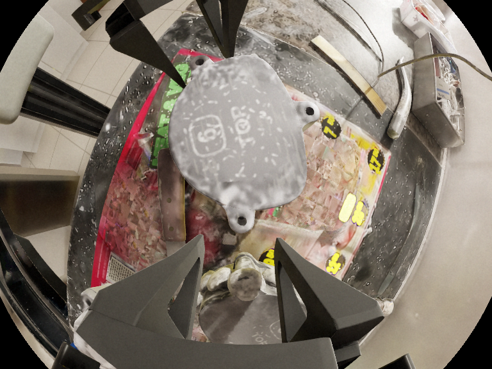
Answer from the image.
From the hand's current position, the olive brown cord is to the right.
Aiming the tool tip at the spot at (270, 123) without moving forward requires 2 cm right and 7 cm up.
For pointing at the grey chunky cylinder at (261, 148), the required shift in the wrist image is up.
